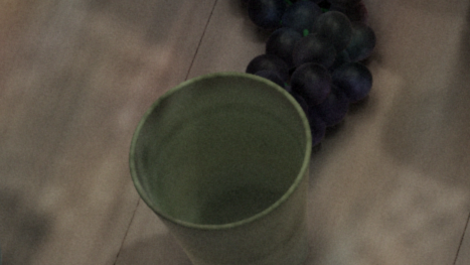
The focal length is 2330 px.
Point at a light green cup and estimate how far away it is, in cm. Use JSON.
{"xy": [252, 234], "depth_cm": 96.7}
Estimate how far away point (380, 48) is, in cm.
108.8
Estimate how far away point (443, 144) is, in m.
1.05
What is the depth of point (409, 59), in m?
1.08
